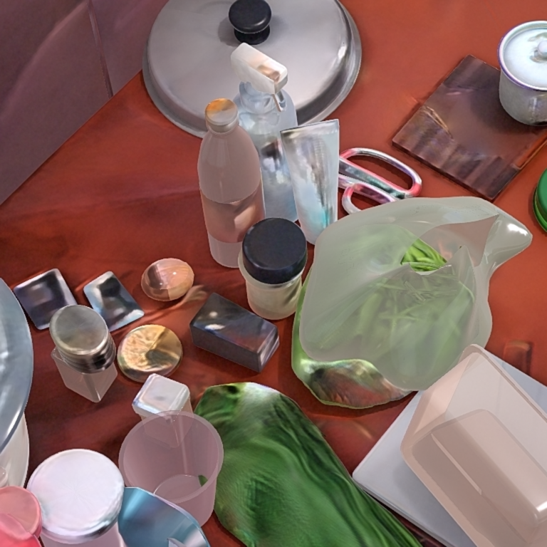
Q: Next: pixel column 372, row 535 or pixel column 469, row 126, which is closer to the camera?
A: Pixel column 372, row 535.
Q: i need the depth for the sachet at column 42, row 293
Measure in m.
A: 1.71 m.
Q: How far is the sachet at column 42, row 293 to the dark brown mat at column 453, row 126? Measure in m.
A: 0.48 m.
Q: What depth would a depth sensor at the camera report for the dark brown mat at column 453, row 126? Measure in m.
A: 1.79 m.
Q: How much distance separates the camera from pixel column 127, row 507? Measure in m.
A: 1.45 m.
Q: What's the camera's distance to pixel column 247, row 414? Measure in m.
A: 1.59 m.
